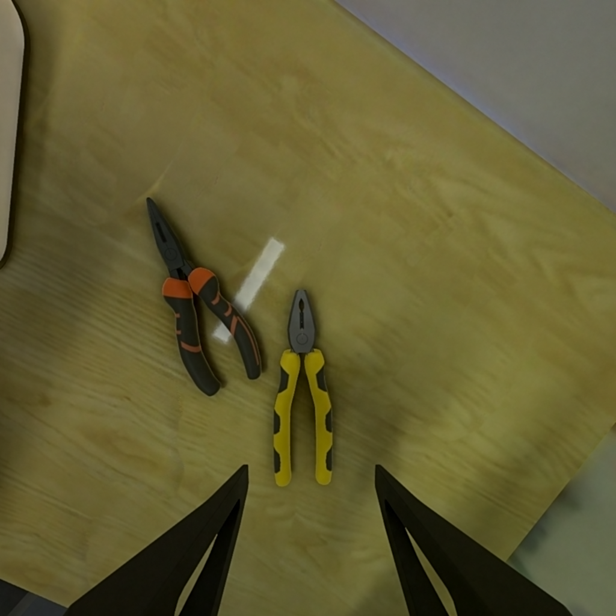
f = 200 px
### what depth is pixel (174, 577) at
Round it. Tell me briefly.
Somewhere near 0.06 metres.

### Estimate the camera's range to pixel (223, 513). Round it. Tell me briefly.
About 0.08 metres from the camera.

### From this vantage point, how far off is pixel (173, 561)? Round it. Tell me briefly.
Somewhere near 0.06 metres.

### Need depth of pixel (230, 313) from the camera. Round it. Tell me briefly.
0.16 metres from the camera.

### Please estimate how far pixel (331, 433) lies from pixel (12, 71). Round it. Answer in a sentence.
I get 0.37 metres.

